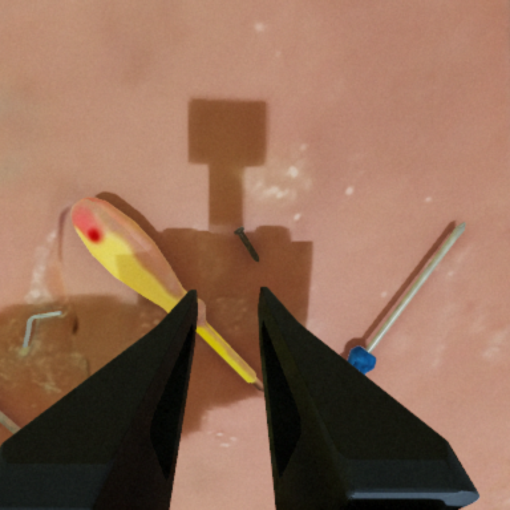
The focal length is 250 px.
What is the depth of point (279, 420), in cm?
8.3
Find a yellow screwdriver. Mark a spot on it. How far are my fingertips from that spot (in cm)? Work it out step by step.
Where the fingertips would meet: at (228, 298), depth: about 11.3 cm
Yellow screwdriver: at (133, 260), depth: about 12.4 cm
Forward = object depth - fingertip depth = 12.4 - 11.3 = 1.1 cm
Right of the fingertips: about -4.8 cm
Down from the fingertips: about -1.7 cm
Distance = sqrt(forward^2 + right^2 + down^2) = sqrt(1.1^2 + (-4.8)^2 + (-1.7)^2) = 5.2 cm
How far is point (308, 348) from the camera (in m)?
0.063
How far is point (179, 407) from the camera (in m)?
0.086
